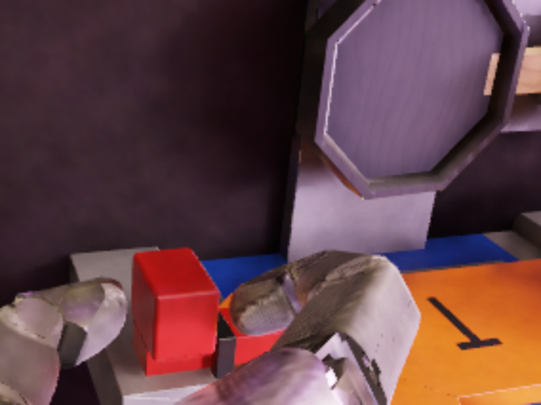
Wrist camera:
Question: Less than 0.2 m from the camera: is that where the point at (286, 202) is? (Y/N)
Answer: N

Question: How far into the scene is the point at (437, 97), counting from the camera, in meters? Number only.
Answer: 0.273

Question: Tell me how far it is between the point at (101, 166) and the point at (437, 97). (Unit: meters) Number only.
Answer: 0.114

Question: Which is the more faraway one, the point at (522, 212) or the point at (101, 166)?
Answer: point at (522, 212)

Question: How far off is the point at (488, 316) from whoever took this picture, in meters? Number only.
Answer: 0.271

